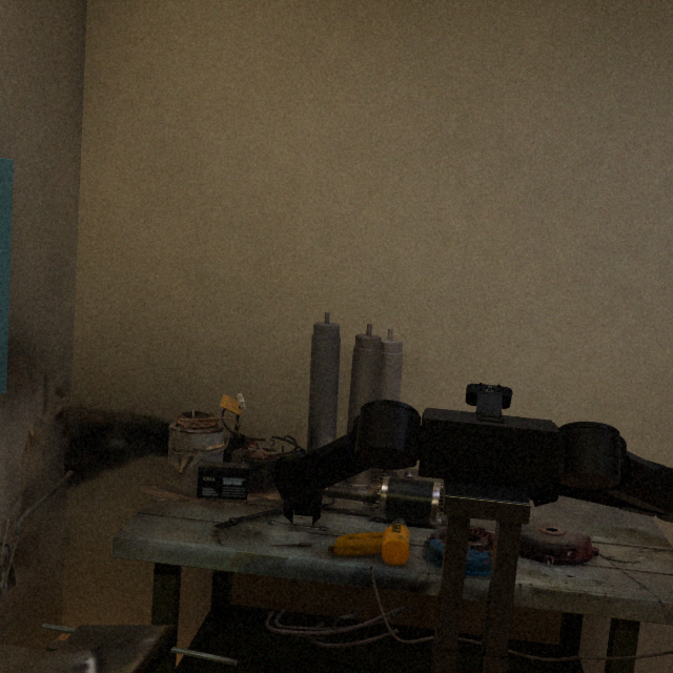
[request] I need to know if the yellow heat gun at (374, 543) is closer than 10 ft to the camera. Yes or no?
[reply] Yes
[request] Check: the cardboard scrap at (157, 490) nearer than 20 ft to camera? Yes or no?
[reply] Yes
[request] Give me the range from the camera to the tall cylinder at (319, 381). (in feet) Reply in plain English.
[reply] Approximately 9.5 ft.
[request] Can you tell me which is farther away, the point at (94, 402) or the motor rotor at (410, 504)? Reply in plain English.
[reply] The farther one is the point at (94, 402).
